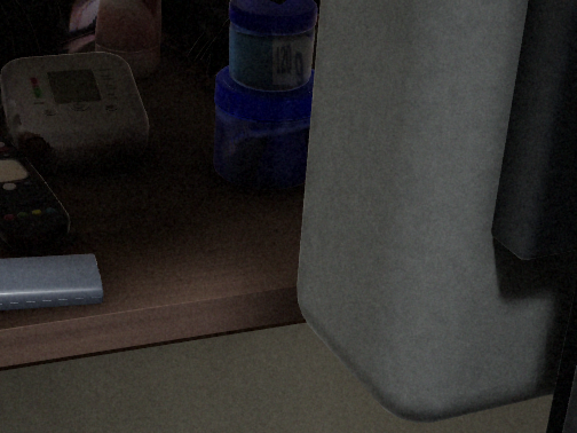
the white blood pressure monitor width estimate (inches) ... 3.8
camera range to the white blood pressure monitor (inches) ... 37.4
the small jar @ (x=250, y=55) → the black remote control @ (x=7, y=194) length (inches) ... 7.1
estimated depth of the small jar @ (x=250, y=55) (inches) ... 35.0
